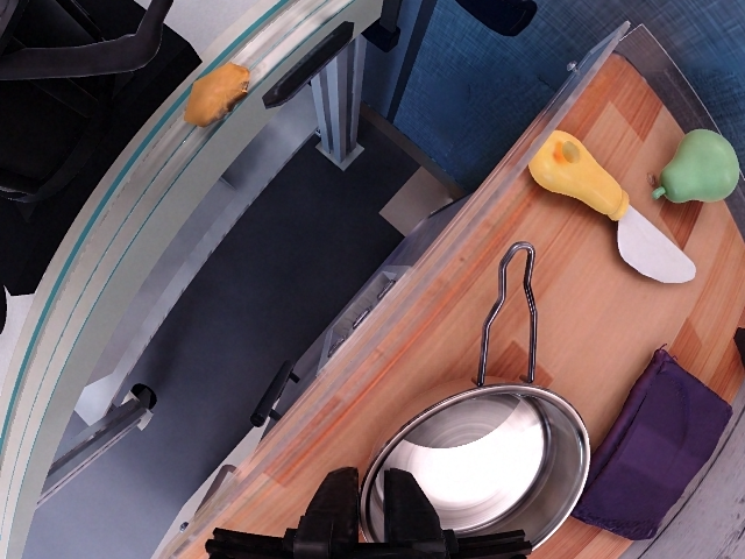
Q1. how far is the purple cloth @ (628, 489) off the gripper centerline, left or right?
A1. For the purple cloth @ (628, 489): 142 mm right.

Q2. Relative to the gripper's current aim, how far over and up or down is the yellow handled toy knife?
A2. Jog 137 mm right and 97 mm up.

Q3. Suppose you drive the end effector forward by 110 mm. Would you still come up short of the point at (190, 7)?
A3. no

